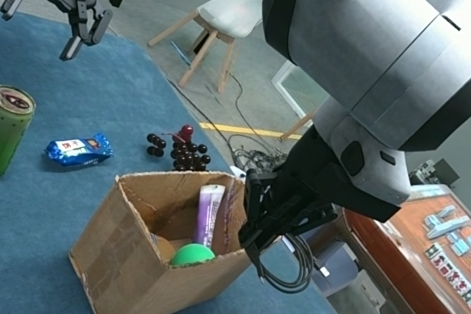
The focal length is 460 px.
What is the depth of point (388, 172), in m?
0.417
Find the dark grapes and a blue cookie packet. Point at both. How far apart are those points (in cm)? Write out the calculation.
Dark grapes: pixel (179, 153), depth: about 87.2 cm
Blue cookie packet: pixel (76, 150), depth: about 72.9 cm
Difference across the image: about 13.4 cm
Depth difference = 87.2 - 72.9 = 14.3 cm
Total distance = sqrt(difference across the image^2 + depth difference^2) = sqrt(13.4^2 + 14.3^2) = 19.6 cm
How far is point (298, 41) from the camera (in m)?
0.336
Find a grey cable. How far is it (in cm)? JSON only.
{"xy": [259, 268], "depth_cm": 53.0}
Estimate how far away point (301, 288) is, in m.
0.584
